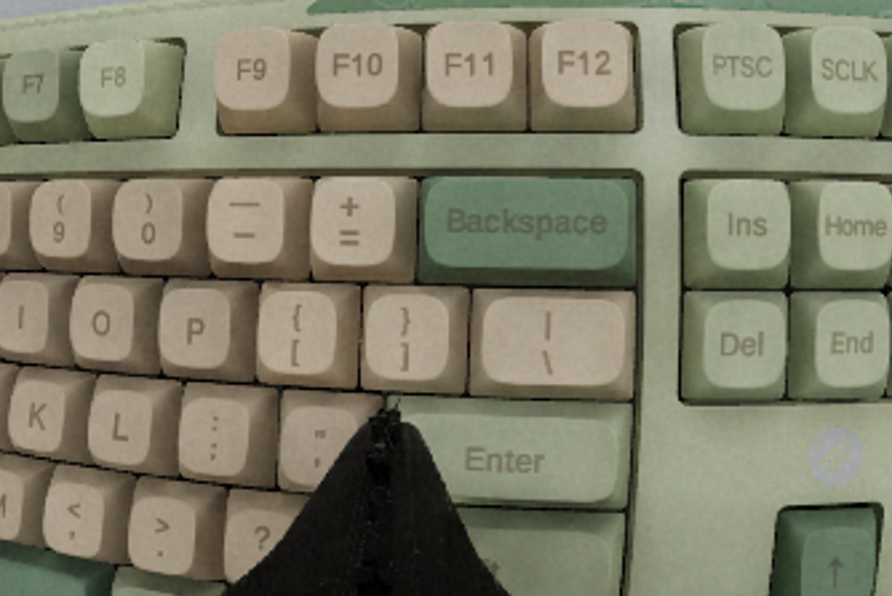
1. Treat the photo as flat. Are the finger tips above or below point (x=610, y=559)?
In the photo, the finger tips are above point (x=610, y=559).
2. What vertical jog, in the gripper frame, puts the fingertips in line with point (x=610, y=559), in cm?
Shift 3.2 cm down.
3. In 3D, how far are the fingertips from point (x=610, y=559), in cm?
Close to 4.9 cm.
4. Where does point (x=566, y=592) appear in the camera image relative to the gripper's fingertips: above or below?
In the camera image, point (x=566, y=592) is below the gripper's fingertips.
